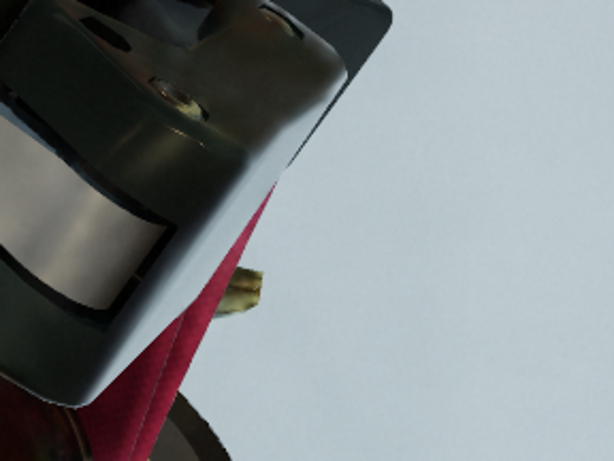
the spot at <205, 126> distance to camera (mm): 430
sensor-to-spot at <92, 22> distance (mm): 440
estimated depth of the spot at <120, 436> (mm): 556
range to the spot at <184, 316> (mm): 552
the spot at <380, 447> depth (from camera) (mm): 886
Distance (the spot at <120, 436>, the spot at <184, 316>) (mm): 15
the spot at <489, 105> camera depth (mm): 939
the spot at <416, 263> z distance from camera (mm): 914
